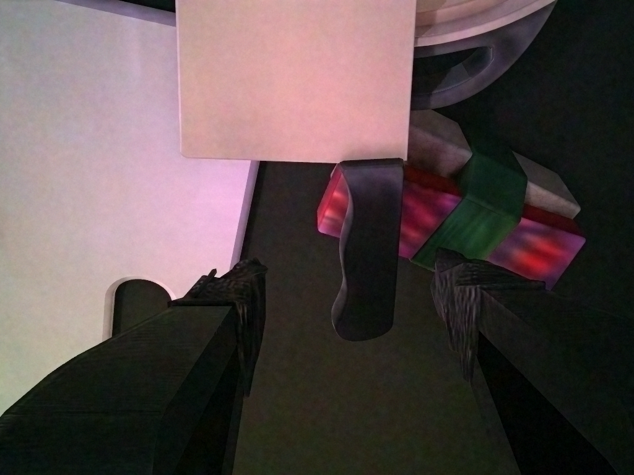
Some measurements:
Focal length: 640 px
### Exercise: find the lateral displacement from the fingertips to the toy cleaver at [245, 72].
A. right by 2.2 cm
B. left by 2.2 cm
B. left by 2.2 cm

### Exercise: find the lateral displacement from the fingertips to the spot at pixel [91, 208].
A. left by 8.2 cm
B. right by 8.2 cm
A. left by 8.2 cm

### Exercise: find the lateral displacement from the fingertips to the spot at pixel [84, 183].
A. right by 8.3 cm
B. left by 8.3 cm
B. left by 8.3 cm

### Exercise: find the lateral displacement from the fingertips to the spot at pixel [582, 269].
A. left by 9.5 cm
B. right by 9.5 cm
B. right by 9.5 cm

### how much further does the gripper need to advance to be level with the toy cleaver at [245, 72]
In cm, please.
1.1 cm

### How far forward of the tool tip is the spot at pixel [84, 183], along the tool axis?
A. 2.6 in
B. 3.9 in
A. 2.6 in

